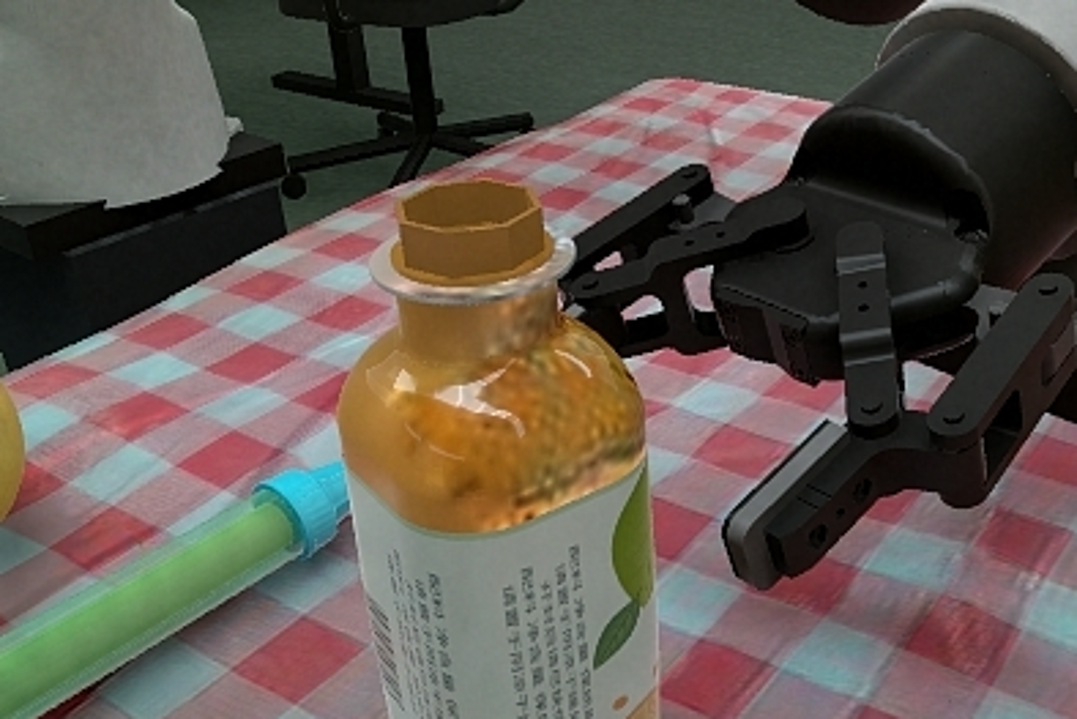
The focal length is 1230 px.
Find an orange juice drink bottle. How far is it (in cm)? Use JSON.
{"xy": [490, 378], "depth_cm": 24.7}
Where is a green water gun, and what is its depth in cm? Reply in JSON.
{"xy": [121, 621], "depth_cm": 38.2}
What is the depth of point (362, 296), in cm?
63.7
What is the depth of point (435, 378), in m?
0.25
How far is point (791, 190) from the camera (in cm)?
35.6
